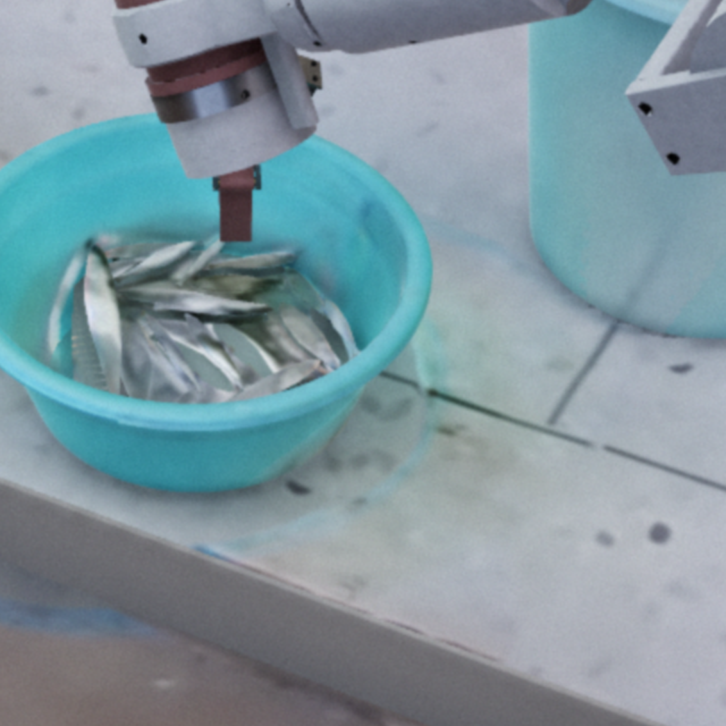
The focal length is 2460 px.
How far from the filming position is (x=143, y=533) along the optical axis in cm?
156.1

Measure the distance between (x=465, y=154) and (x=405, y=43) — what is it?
834mm

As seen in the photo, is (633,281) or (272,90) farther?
(633,281)

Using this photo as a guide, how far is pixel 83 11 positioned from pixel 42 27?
0.129ft

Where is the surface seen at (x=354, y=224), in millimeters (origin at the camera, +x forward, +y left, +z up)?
(1672, 5, 94)

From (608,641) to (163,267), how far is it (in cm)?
42.4

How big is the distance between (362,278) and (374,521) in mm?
183

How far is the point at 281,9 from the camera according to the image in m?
1.048

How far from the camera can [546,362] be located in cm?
169.9

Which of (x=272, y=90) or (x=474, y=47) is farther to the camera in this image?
(x=474, y=47)

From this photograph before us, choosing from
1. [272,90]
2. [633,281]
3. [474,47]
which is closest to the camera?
[272,90]

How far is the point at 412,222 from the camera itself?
1.623 metres

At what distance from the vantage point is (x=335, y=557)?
1.555m

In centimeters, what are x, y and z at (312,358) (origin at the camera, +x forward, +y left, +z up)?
(165.3, 3.4, 0.3)

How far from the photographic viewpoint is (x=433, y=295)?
174.4 centimetres

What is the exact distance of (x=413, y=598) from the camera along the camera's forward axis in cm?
153.3

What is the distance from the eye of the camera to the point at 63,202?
1676mm
